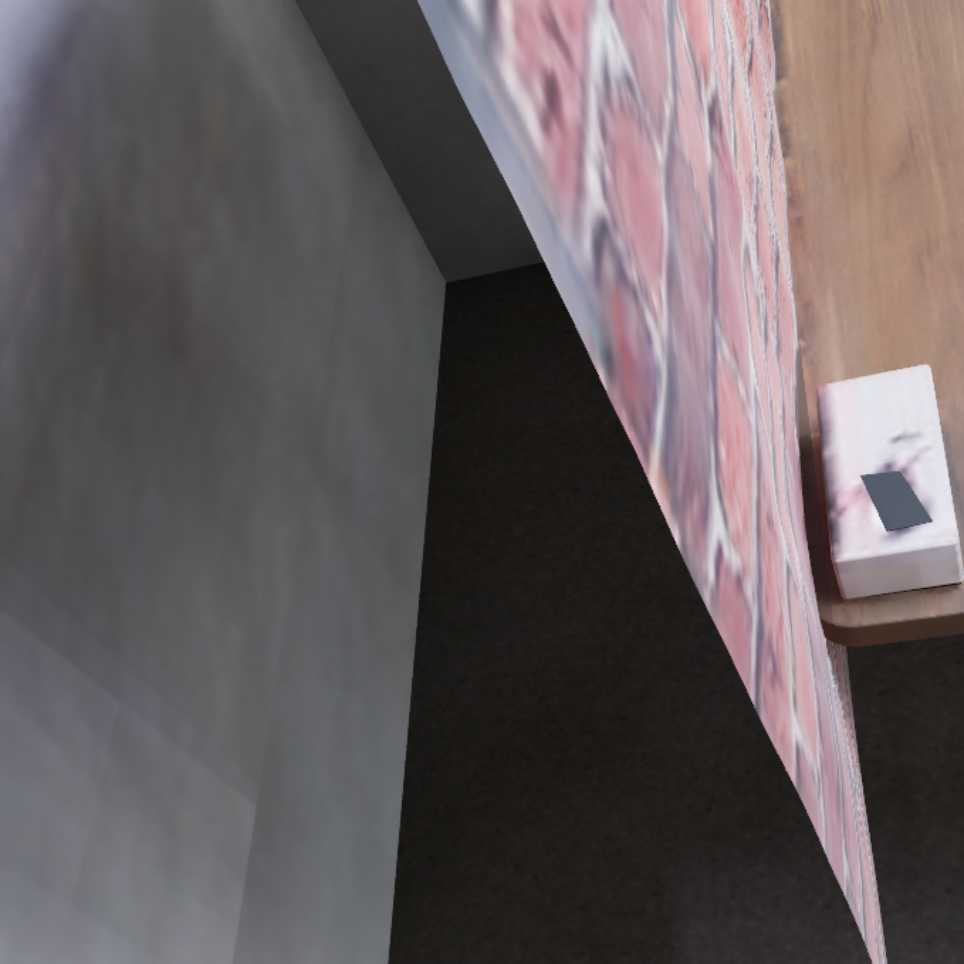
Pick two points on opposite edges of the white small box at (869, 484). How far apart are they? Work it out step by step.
Actual span ≈ 7.2 cm
Opposite edges: (824, 491), (948, 473)
Span in the image = √((948 − 824)² + (491 − 473)²) = 125 px
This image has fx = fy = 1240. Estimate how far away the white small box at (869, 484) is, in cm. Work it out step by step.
Distance from the camera = focal length × actual span / span in the image = 1240 × 7.2 / 125 = 71.4 cm
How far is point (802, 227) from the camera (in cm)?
94.4
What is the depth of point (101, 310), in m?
1.329
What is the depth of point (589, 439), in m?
2.094
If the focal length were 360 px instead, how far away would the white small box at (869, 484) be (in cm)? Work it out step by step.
Distance from the camera = focal length × actual span / span in the image = 360 × 7.2 / 125 = 20.7 cm
